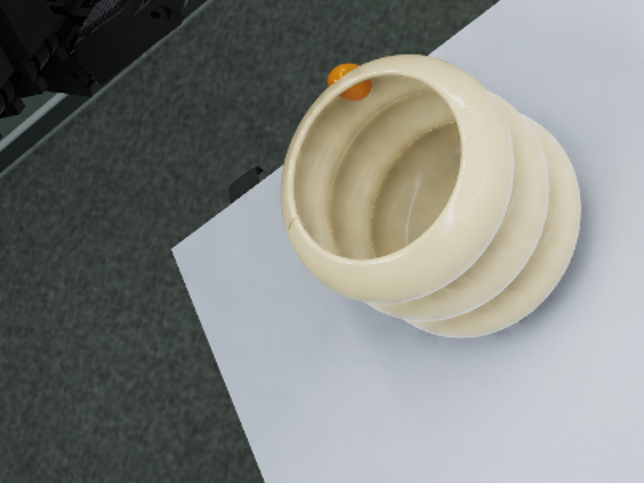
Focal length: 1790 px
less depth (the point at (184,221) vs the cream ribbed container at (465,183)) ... The cream ribbed container at (465,183).
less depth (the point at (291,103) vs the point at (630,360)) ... The point at (630,360).
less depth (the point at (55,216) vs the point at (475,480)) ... The point at (475,480).
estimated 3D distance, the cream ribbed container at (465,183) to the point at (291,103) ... 101.5 cm.
